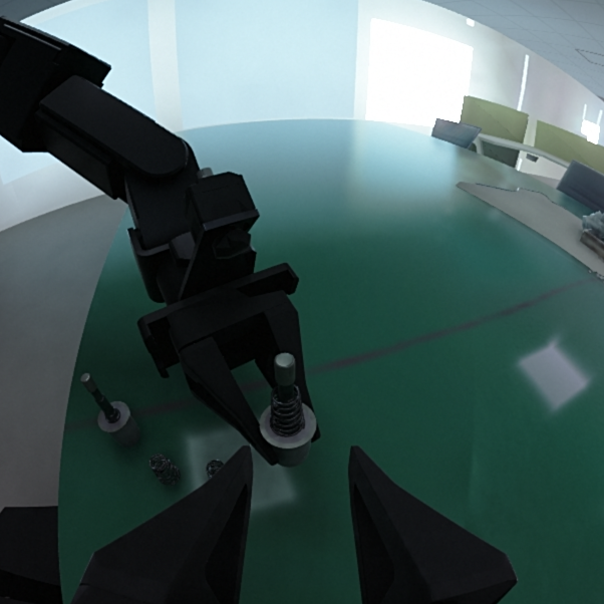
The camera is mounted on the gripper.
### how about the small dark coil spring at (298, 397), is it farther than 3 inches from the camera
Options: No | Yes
Yes

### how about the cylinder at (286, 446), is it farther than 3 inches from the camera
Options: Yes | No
Yes

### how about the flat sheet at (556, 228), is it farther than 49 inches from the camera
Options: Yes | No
No

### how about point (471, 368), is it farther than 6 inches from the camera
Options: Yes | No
Yes

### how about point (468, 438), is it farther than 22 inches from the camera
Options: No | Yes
No

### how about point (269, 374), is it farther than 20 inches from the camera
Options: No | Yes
No

